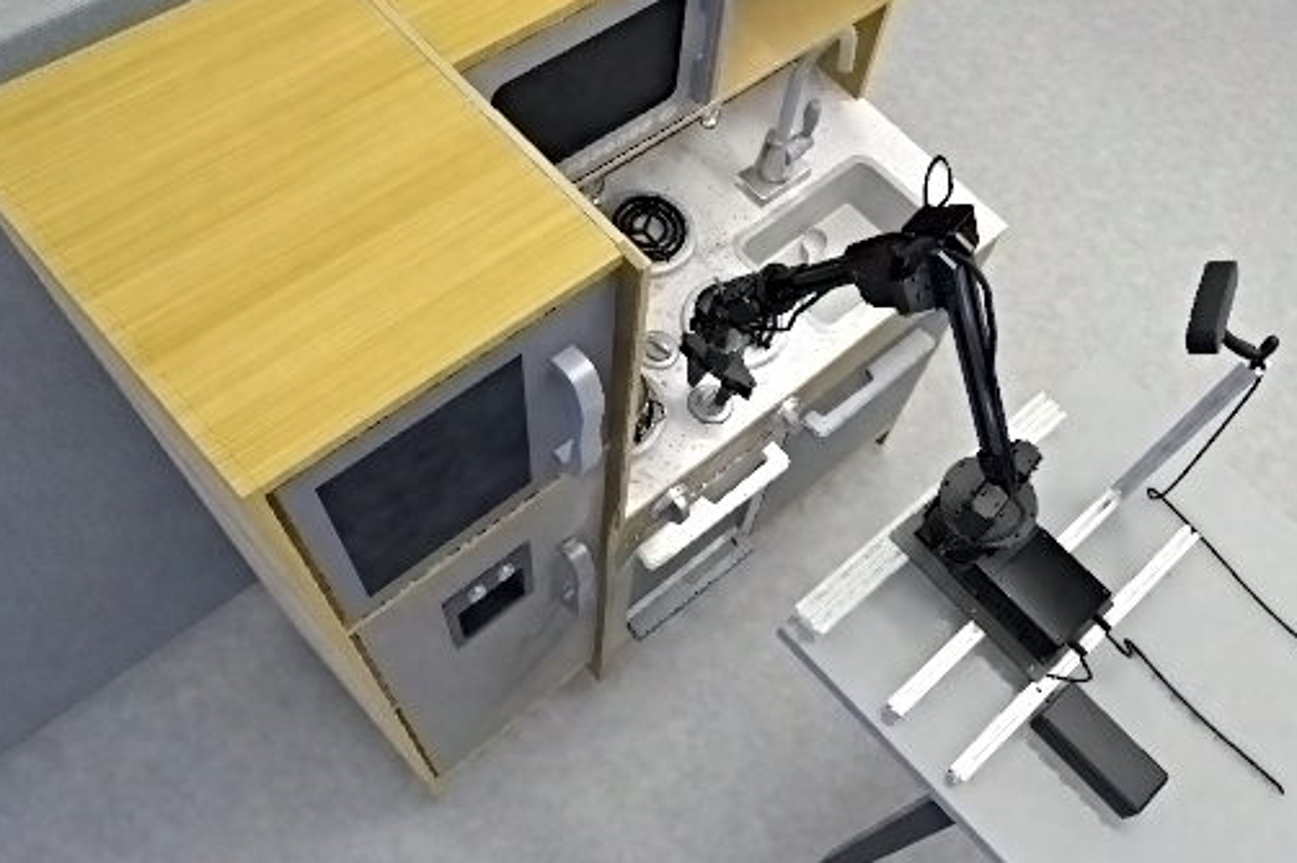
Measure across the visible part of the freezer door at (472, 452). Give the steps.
True size ≈ 28.5 cm
Edges: (311, 557), (612, 363)
Apparent size = sqrt((612 - 311)^2 + (557 - 363)^2) = 358 px
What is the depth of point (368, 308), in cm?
71.0
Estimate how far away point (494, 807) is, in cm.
161.4
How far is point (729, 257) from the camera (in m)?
1.331
